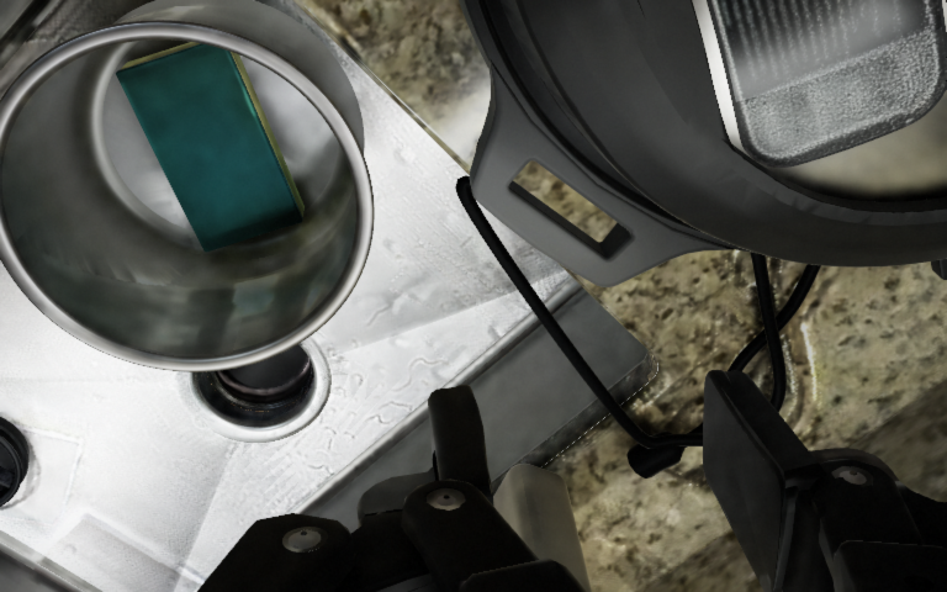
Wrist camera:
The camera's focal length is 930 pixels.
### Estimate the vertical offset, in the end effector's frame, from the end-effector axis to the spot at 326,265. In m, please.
Down by 0.083 m.

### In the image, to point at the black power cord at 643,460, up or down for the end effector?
Down.

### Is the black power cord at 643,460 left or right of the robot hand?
Right.

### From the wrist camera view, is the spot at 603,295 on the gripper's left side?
Nope.

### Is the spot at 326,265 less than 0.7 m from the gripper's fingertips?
Yep.

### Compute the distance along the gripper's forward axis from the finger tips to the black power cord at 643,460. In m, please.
0.327 m.

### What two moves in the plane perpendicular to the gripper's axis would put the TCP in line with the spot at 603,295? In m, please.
Right by 0.079 m, down by 0.085 m.

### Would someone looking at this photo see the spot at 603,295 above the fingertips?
Yep.

